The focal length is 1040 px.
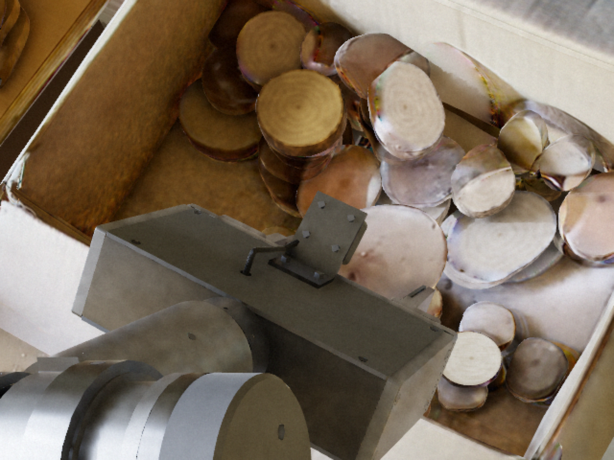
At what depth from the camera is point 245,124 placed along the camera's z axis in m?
0.784

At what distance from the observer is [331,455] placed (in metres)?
0.424

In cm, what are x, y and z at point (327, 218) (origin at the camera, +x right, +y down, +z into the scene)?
(1.0, -0.6, 49.5)

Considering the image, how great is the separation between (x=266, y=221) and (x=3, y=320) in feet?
0.675

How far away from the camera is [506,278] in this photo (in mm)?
734

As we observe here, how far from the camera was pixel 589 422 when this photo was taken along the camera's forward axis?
2.031 feet

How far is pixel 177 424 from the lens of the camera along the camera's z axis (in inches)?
10.13

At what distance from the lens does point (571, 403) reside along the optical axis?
0.560 m

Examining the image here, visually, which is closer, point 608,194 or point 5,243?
point 5,243

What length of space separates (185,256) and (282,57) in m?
0.340

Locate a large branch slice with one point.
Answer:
(302, 112)

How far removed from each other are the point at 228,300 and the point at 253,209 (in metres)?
0.357

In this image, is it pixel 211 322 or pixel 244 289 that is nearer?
pixel 211 322

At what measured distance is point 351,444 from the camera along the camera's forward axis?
420 mm

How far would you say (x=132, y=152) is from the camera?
78.0 cm

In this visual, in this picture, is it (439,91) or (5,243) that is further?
(439,91)

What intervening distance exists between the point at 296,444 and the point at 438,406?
1.438 feet

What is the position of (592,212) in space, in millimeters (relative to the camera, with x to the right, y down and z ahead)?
(199, -12, 728)
